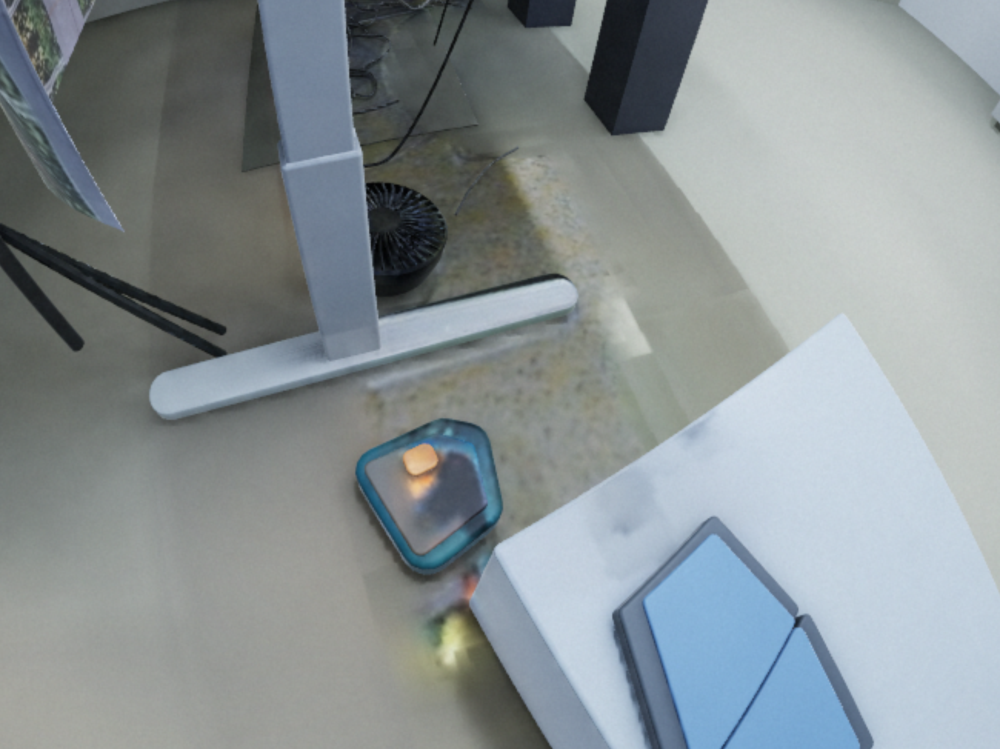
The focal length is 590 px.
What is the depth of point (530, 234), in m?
1.03
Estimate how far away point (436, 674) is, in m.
0.62
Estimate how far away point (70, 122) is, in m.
1.16
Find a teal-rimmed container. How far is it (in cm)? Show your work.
Location: (451, 472)
Edge pixels: (380, 522), (495, 465)
Size in the image = sqrt((495 - 380)**2 + (522 - 465)**2) = 128 px
Real size ~ 16.1 cm
Distance from the camera = focal length * real size / size in the image = 590 * 16.1 / 128 = 74.2 cm
